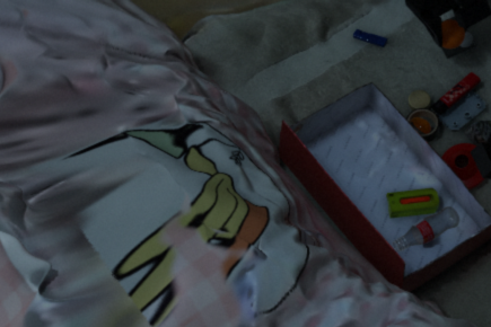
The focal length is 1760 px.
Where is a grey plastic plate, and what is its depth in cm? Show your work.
Position in the image: (454, 114)
Edges: (443, 125), (481, 99)
Size in the image = sqrt((481 - 443)^2 + (125 - 99)^2) = 46 px
Real size ≈ 7.0 cm
Distance = focal length * real size / size in the image = 1760 * 7.0 / 46 = 267.8 cm
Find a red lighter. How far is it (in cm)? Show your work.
Position in the image: (447, 99)
Edges: (435, 111), (477, 75)
Size in the image = sqrt((477 - 435)^2 + (111 - 75)^2) = 55 px
Real size ≈ 8.4 cm
Distance = focal length * real size / size in the image = 1760 * 8.4 / 55 = 268.8 cm
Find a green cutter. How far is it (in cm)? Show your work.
Position in the image: (419, 205)
Edges: (388, 205), (438, 199)
Size in the image = sqrt((438 - 388)^2 + (205 - 199)^2) = 50 px
Real size ≈ 7.2 cm
Distance = focal length * real size / size in the image = 1760 * 7.2 / 50 = 253.4 cm
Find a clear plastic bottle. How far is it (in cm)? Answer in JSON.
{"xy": [424, 227], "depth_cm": 243.3}
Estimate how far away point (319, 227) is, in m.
2.398
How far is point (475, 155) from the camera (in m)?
2.300
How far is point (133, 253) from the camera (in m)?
2.252
